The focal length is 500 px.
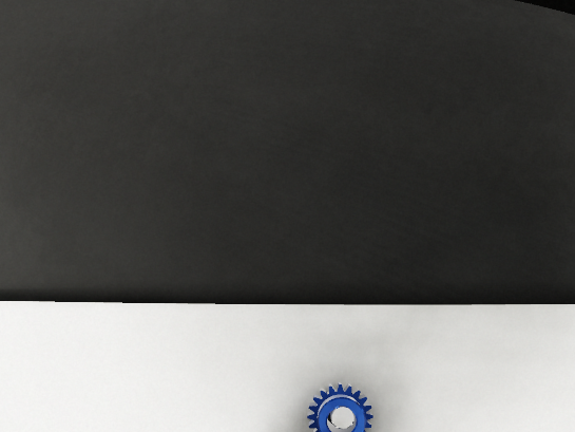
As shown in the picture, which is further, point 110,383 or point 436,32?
point 436,32

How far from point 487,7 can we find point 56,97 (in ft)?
0.686

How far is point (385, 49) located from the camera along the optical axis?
0.210 m

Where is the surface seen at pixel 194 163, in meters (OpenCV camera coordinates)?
(-0.038, -0.022, 0.201)

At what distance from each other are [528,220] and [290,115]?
0.350 ft

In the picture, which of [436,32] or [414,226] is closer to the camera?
[414,226]

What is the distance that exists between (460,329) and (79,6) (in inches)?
9.34

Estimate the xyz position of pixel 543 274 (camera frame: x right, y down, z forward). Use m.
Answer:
(0.103, 0.021, 0.180)

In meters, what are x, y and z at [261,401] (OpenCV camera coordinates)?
(-0.010, 0.066, 0.168)

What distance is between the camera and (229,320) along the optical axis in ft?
0.579

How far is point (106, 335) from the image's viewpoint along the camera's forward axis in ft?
0.584

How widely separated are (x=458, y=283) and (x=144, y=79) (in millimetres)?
160

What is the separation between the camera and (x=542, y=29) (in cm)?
21.1

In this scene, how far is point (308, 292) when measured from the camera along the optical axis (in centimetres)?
18.4

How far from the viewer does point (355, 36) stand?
213 mm

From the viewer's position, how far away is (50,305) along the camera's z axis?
183 mm

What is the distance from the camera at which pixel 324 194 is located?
19.4 centimetres

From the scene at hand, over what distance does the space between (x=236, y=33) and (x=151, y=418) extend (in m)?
0.167

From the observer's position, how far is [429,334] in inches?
6.71

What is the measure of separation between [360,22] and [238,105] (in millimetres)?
68
